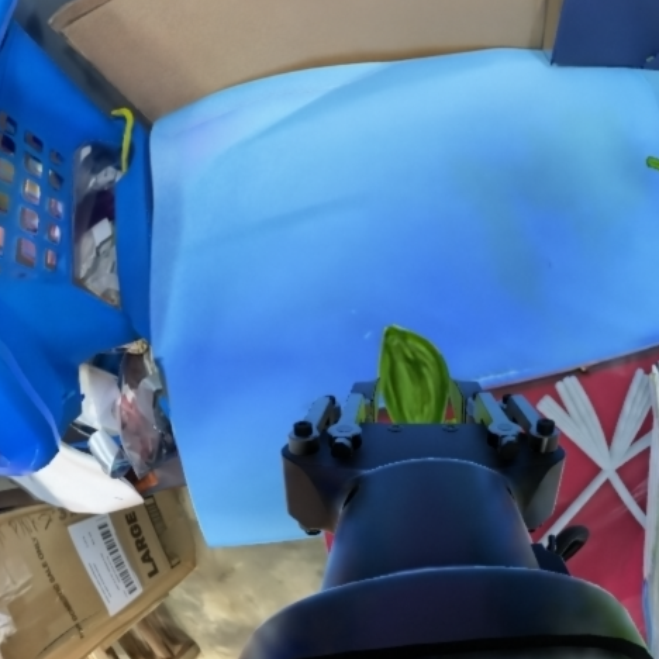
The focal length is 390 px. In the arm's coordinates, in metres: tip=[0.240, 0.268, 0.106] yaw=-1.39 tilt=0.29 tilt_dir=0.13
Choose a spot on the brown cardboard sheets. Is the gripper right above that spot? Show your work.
Brown cardboard sheets: at (361, 13)
Where the gripper would land: (410, 380)
Offset right in the picture ≈ -0.035 m
Offset up in the picture ≈ 0.309 m
Picture right, in the arm's axes = (cos(yaw), sin(yaw)) = (cos(-1.39), sin(-1.39)) = (0.180, -0.984)
Picture up, in the arm's axes = (-sin(yaw), cos(yaw)) = (0.984, 0.180)
Move = offset right * picture right + offset up * picture up = -0.035 * (0.180, -0.984) + 0.309 * (0.984, 0.180) = (0.298, 0.090) m
Target = tip + move = (0.240, 0.268) + (0.298, 0.090) = (0.538, 0.358) m
Distance to move = sqrt(0.298^2 + 0.090^2) = 0.311 m
Lined up (within 0.02 m)? 0.311 >= 0.02, so no
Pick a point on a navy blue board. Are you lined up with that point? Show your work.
Navy blue board: at (632, 11)
Where the gripper would land: (410, 380)
Offset right in the picture ≈ 0.250 m
Offset up in the picture ≈ 0.360 m
Picture right, in the arm's axes = (cos(yaw), sin(yaw)) = (cos(-1.39), sin(-1.39)) = (0.180, -0.984)
Picture up, in the arm's axes = (-sin(yaw), cos(yaw)) = (0.984, 0.180)
Move = offset right * picture right + offset up * picture up = 0.250 * (0.180, -0.984) + 0.360 * (0.984, 0.180) = (0.399, -0.181) m
Target = tip + move = (0.240, 0.268) + (0.399, -0.181) = (0.639, 0.087) m
Distance to move = sqrt(0.399^2 + (-0.181)^2) = 0.438 m
Lined up (within 0.02 m)? 0.438 >= 0.02, so no
